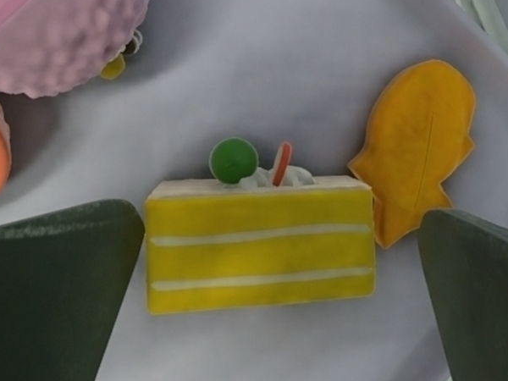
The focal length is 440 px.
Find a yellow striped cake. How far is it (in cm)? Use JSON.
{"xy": [192, 262], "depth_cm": 11.9}
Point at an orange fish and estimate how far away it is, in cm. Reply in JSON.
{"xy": [412, 112], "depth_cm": 14.2}
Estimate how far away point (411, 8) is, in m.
0.15
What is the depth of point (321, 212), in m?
0.12
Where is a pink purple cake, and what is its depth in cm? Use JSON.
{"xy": [59, 2], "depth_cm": 9.0}
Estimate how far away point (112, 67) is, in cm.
12.7
